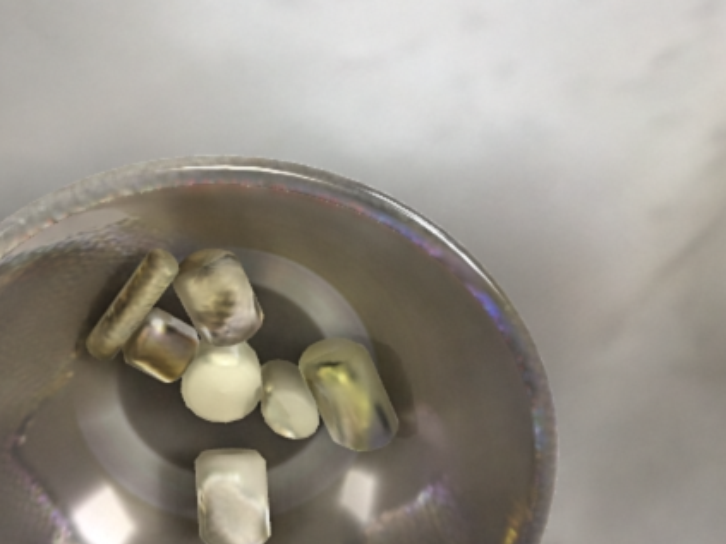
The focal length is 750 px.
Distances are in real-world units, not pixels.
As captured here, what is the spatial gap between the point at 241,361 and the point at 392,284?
43 millimetres

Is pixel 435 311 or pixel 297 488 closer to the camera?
pixel 435 311

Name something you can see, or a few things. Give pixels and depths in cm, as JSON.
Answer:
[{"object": "white chunk", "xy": [244, 513], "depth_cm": 20.2}]

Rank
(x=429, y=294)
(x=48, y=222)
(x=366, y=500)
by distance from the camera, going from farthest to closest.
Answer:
(x=366, y=500)
(x=429, y=294)
(x=48, y=222)

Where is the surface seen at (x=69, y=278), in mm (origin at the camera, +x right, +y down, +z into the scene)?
(-69, 2, 172)

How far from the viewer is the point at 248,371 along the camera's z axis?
189mm

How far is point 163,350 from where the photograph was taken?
0.18m

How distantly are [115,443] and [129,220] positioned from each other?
77 mm

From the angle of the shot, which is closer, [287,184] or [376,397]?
[287,184]

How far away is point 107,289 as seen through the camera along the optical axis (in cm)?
18.4

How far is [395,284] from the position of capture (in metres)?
0.18

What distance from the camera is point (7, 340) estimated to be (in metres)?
0.17

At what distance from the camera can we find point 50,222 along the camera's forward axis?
5.34 inches

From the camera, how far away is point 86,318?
187 mm

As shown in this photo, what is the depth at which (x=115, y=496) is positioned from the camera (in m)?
0.21

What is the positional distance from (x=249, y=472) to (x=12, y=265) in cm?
8.9

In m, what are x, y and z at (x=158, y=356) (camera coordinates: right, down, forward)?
(-0.051, 0.021, 0.184)

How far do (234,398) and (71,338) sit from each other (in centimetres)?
4.5
